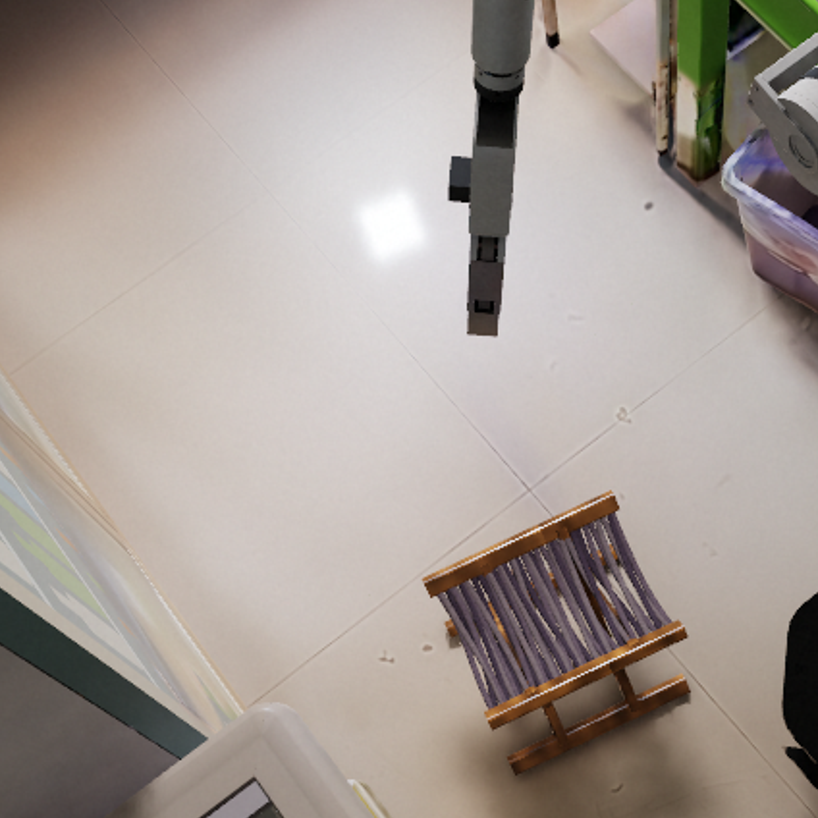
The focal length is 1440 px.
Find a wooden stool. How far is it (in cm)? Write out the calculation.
Pixel: (516, 612)
Opposite edges: (472, 675), (649, 590)
Span in the image = sqrt((649 - 472)**2 + (675 - 590)**2) = 196 px
True span ~ 29.2 cm
Depth = focal length * true span / span in the image = 1440 * 29.2 / 196 = 214.5 cm
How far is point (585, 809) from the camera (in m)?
2.306
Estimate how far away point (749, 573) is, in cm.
240.9
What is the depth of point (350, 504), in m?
2.512
